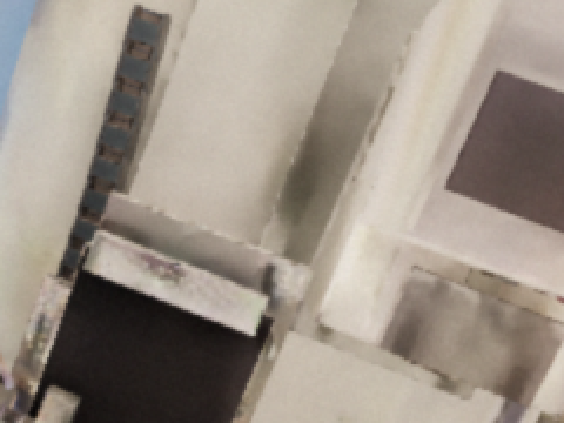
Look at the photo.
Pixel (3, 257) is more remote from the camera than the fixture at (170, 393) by 81 mm.
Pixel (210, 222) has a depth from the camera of 323 mm.
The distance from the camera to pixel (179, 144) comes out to 321 mm.
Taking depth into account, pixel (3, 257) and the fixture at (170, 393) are 169 mm apart.
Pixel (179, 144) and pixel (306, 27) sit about 100 mm from each other.
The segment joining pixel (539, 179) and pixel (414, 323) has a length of 85 mm.
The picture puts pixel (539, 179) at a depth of 172 mm.
